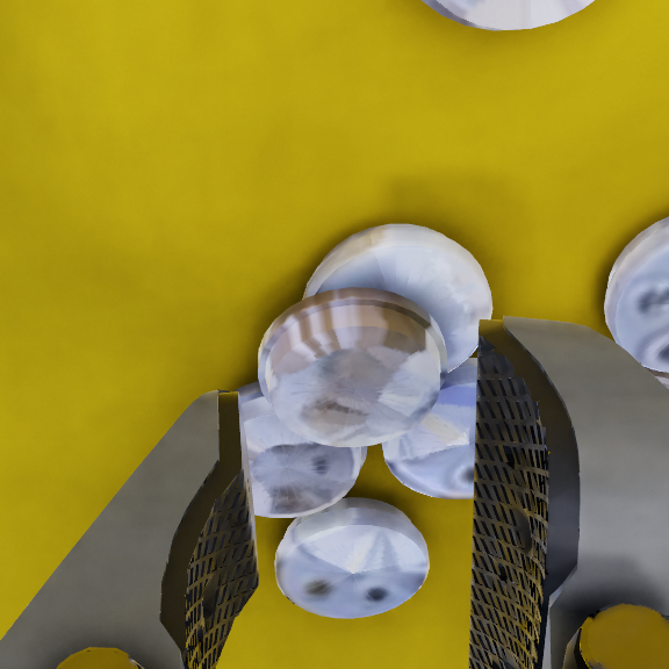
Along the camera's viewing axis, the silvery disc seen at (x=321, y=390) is 134 mm out.
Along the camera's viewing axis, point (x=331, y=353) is 130 mm out.
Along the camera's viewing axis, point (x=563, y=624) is 85 mm out.
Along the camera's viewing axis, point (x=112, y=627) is 96 mm out.
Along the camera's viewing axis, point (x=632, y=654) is 76 mm out.
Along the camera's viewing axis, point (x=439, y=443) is 152 mm out.
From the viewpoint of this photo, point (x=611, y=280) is 138 mm away.
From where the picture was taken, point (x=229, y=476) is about 110 mm away.
